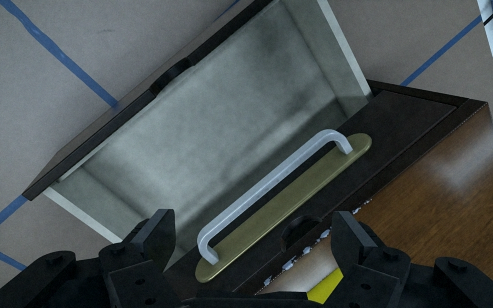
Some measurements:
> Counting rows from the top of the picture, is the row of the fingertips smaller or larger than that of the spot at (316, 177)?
larger
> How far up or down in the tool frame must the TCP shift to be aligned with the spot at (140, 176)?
0.034 metres down
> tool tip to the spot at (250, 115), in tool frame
0.005 metres left; 0.040 metres up; 0.244 metres forward
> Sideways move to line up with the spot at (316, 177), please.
0.058 metres right
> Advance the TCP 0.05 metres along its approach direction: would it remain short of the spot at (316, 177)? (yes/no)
yes
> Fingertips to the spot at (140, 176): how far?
0.257 metres
